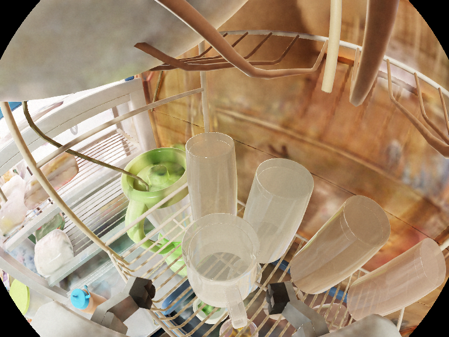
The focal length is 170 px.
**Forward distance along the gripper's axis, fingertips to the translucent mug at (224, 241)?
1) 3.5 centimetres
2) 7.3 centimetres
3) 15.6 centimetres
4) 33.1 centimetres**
1

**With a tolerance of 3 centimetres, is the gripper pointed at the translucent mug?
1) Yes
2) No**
1

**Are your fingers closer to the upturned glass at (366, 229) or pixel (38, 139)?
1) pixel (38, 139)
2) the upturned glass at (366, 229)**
2

